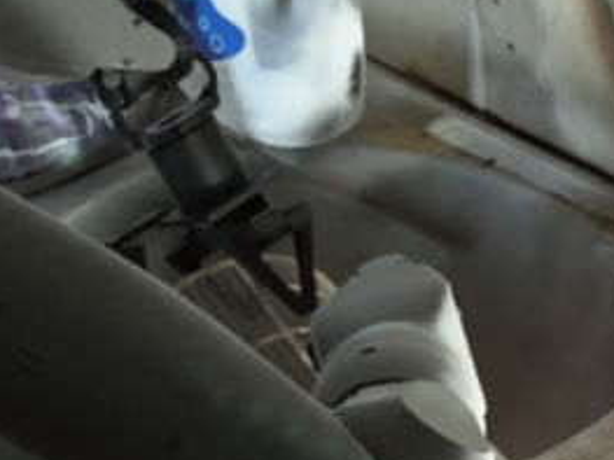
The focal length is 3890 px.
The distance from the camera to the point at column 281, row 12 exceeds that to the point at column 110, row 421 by 0.92 meters.
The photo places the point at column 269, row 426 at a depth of 2.01 meters.
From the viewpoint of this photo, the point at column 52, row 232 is 2.00 meters away.
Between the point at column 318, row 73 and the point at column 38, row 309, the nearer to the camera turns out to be the point at column 38, row 309.
